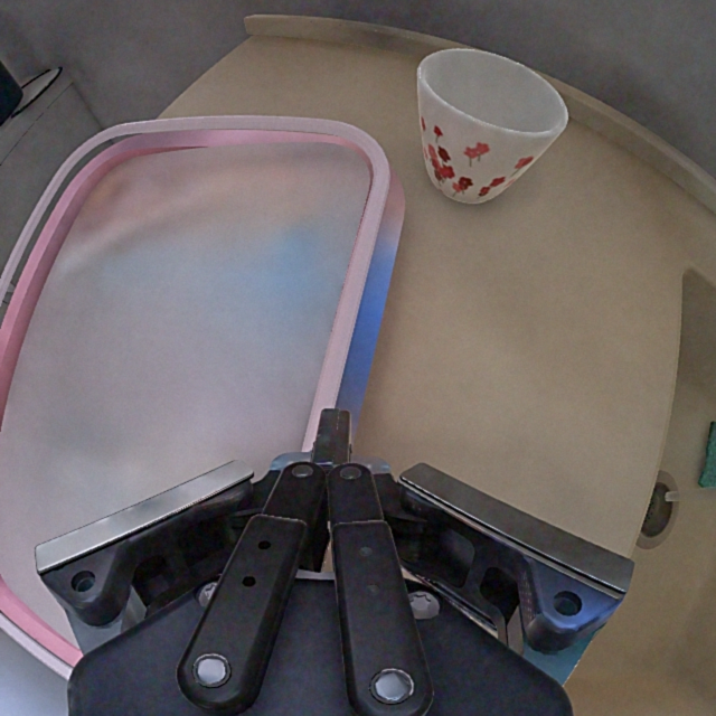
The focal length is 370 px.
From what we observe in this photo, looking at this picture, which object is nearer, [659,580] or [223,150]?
[223,150]

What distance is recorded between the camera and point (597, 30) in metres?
0.18

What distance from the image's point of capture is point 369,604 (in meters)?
0.05

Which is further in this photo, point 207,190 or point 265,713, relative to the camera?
point 207,190

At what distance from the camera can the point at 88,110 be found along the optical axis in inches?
19.61

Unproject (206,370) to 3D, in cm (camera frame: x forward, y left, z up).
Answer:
(15.1, 6.6, -0.6)

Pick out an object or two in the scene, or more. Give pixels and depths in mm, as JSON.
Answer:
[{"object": "white mug", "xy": [493, 100], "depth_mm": 198}, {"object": "pink rectangular container", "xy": [354, 368], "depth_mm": 161}]

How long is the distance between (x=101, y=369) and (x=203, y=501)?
0.13 m

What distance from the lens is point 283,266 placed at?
6.34 inches

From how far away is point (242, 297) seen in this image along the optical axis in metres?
0.16

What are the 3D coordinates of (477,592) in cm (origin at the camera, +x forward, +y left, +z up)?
(7.2, -2.8, -5.6)

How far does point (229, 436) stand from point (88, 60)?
73.2 centimetres

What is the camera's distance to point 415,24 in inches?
10.18

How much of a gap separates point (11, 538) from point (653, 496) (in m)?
0.64

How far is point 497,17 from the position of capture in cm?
21.9

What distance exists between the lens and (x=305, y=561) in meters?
0.07

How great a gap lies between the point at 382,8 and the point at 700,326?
0.47m
